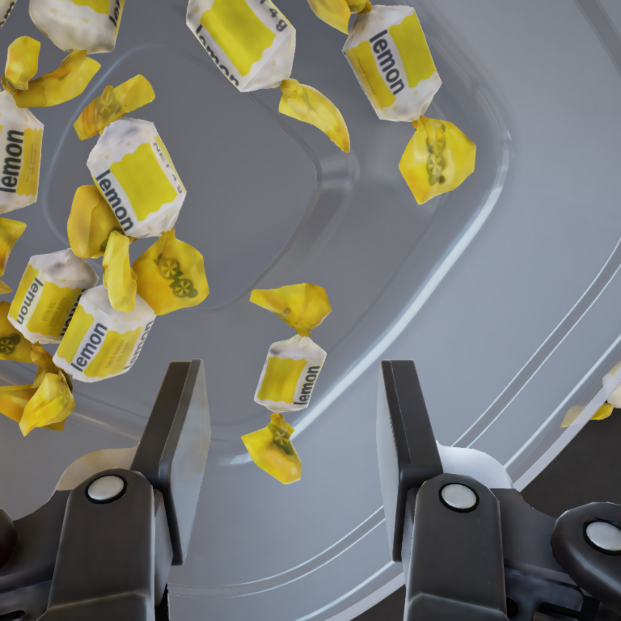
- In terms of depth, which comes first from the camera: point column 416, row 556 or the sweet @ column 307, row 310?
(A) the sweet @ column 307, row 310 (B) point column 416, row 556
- (B) point column 416, row 556
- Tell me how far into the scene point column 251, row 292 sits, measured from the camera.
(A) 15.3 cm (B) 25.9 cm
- (A) 15.3 cm
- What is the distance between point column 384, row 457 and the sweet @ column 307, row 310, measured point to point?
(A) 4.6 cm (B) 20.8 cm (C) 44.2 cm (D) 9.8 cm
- (A) 4.6 cm
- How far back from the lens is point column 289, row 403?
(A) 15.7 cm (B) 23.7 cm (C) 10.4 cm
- (A) 15.7 cm
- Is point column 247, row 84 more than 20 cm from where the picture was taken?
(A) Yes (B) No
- (B) No
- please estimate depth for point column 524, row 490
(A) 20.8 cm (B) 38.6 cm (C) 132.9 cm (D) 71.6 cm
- (A) 20.8 cm
